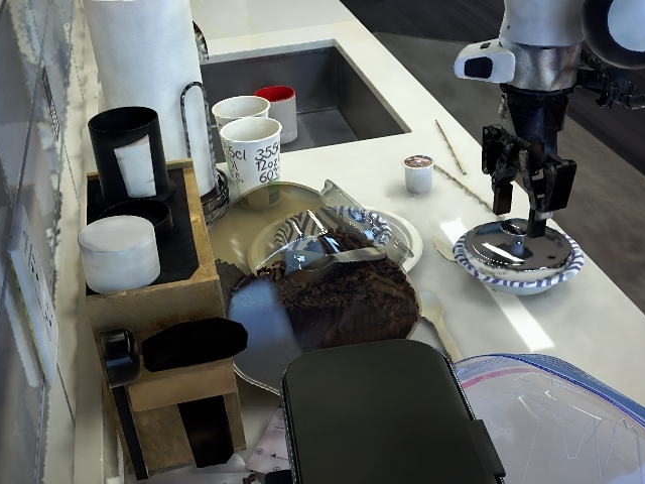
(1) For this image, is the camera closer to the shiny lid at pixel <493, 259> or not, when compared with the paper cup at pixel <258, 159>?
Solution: Yes.
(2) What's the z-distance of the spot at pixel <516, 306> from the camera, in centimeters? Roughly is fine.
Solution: 103
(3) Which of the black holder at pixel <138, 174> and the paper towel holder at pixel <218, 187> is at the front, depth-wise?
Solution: black holder
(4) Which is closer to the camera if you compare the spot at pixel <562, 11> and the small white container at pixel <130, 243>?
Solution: small white container at pixel <130, 243>
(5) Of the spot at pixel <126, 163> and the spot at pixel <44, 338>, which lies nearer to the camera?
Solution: spot at pixel <44, 338>
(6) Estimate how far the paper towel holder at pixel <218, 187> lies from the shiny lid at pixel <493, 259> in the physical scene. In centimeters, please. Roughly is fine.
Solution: 42
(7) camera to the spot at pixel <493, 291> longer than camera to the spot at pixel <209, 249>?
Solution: Yes.
